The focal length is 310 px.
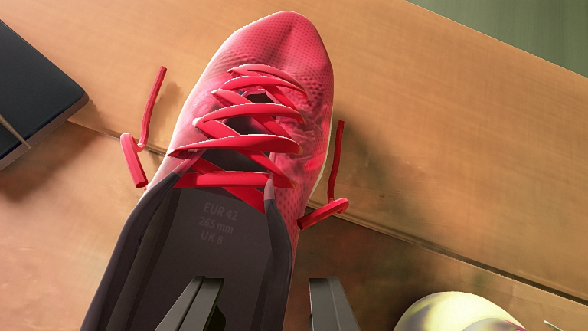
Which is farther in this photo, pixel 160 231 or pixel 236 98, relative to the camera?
pixel 160 231

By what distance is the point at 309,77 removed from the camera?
19.2 centimetres

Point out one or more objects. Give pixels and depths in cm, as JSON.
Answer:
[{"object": "red shoelace", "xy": [135, 162], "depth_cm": 12.8}, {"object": "red sneaker", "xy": [281, 165], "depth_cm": 13.2}]

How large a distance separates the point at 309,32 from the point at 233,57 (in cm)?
6.8

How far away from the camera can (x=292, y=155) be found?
0.140 m

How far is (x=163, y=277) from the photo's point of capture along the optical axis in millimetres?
178

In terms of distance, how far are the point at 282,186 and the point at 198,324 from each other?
0.056 meters

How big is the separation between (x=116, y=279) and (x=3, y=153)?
0.483 feet

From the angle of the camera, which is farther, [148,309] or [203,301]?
[148,309]

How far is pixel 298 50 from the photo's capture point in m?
0.209

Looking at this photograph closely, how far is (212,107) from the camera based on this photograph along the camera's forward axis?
148 mm

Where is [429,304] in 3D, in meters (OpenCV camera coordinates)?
(0.092, 0.095, 0.211)

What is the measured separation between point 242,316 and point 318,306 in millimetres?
88

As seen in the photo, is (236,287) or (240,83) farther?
(236,287)

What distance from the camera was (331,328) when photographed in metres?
0.099

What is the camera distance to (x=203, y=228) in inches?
7.61

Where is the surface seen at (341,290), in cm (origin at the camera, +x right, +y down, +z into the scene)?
(1.8, 4.7, 11.8)

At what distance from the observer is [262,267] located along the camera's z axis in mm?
190
